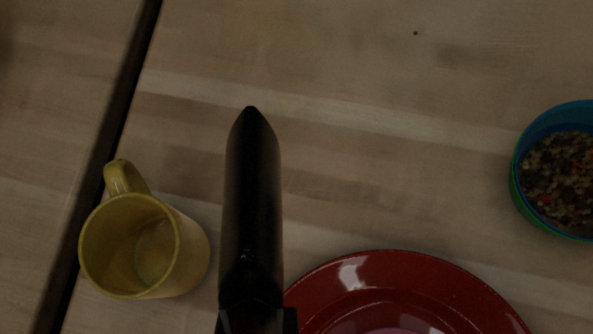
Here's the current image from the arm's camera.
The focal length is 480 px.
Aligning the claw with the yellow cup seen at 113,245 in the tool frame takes 14.1 cm to the left and 6.6 cm down.
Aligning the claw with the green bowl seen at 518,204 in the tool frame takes 21.8 cm to the right and 2.4 cm down.
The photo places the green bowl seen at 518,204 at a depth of 41.7 cm.
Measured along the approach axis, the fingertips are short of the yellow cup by 25.7 cm.
